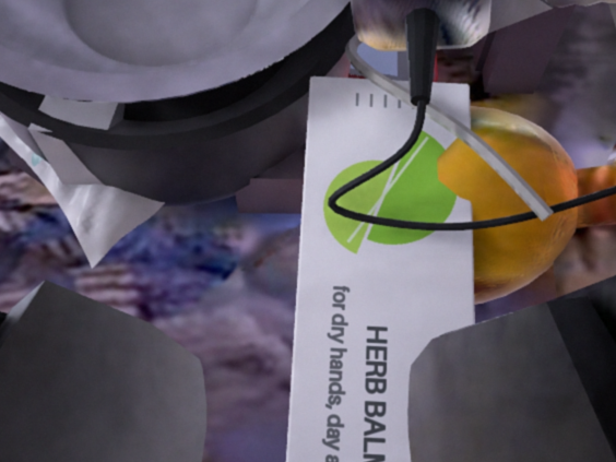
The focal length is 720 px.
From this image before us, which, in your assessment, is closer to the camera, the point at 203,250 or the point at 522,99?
the point at 203,250

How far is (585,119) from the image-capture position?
0.975 ft

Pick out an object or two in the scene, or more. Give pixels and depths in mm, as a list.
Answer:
- light grey strip [487, 155]: 183 mm
- white plastic packet [72, 185]: 244 mm

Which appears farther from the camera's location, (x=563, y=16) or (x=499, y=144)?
(x=563, y=16)

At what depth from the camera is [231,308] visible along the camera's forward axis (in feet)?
0.85

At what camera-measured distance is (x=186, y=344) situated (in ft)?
0.83

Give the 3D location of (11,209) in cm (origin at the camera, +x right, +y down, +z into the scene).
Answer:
(-11.3, -0.8, 27.7)

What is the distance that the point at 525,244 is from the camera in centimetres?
19.9

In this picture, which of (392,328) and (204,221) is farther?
(204,221)

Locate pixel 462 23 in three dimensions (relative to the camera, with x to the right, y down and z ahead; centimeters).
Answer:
(4.1, -5.5, 19.1)

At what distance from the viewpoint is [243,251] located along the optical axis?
0.873 ft

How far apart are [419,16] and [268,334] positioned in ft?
0.40

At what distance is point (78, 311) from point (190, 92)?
14.5 cm

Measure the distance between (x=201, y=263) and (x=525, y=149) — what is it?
0.405ft

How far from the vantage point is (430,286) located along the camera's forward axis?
18.7 centimetres

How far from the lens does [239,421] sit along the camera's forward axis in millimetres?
246

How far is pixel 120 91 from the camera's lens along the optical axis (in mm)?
187
